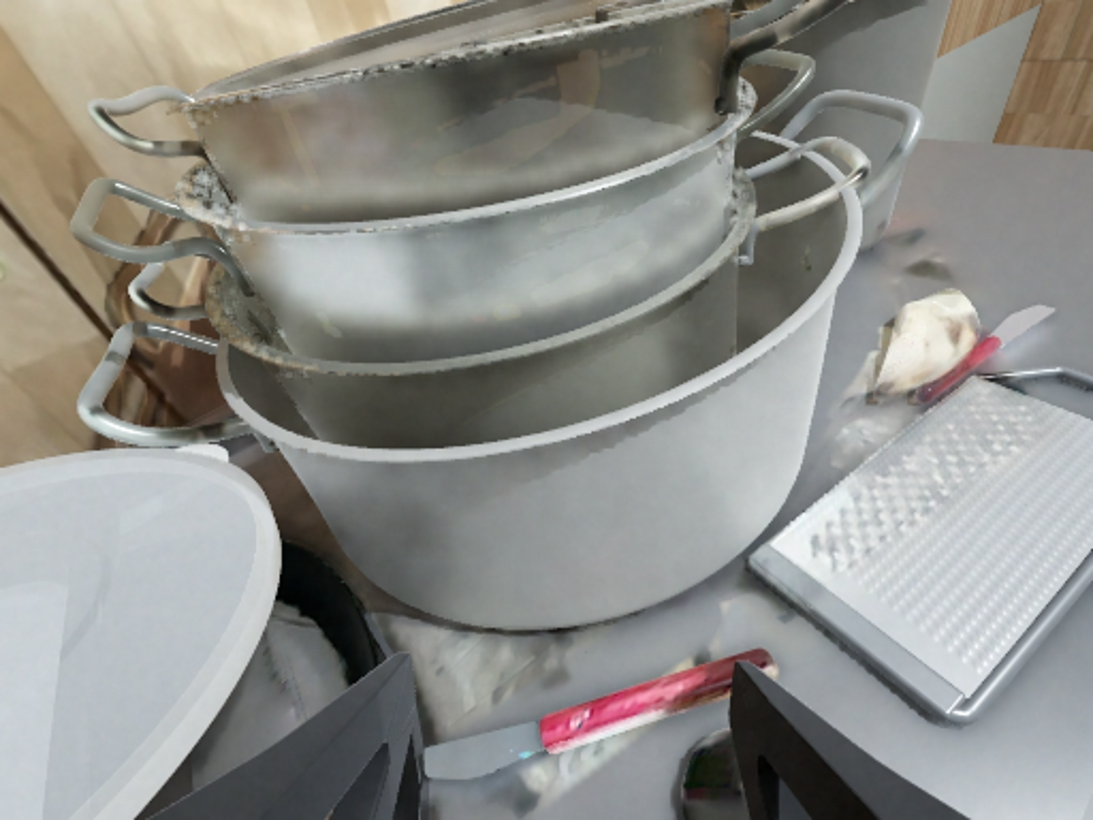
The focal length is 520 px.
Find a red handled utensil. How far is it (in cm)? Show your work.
Position in the image: (701, 686)
Edges: (424, 770), (776, 664)
Apparent span = √((776 − 424)² + (770 − 664)²) = 368 px
Actual span ≈ 17.1 cm
Depth = focal length × actual span / apparent span = 520 × 17.1 / 368 = 24.2 cm
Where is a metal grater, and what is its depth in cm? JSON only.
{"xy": [965, 552], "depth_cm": 27.5}
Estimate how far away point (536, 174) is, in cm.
18.6
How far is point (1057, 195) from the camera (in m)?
0.56
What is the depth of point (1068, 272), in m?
0.46
